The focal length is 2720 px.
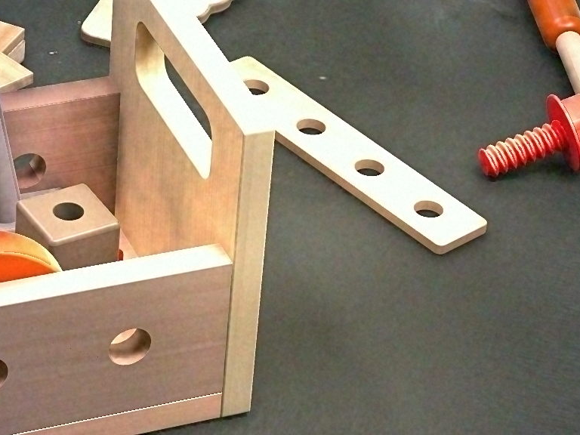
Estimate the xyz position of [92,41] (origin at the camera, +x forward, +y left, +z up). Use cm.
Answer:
(118.4, 8.6, 7.7)

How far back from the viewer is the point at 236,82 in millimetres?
937

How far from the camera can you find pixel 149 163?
1010mm

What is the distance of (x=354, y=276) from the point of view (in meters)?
1.067

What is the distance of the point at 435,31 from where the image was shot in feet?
4.010

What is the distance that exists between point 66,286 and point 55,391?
43 mm

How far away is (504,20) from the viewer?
4.054 feet

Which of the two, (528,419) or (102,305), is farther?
(528,419)

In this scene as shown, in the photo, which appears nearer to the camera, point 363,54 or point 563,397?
point 563,397

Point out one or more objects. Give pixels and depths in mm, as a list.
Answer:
- red slotted screw [579,116]: 1121 mm
- light wooden strip [339,151]: 1127 mm

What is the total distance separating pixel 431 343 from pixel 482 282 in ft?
0.154

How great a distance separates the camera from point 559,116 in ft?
3.699

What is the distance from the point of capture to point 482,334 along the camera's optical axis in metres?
1.044

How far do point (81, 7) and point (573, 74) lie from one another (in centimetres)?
22.1

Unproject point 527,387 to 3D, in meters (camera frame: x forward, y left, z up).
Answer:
(1.020, -0.089, -0.064)

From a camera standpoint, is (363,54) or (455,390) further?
(363,54)

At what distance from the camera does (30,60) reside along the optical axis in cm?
117.3

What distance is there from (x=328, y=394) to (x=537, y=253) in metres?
0.131
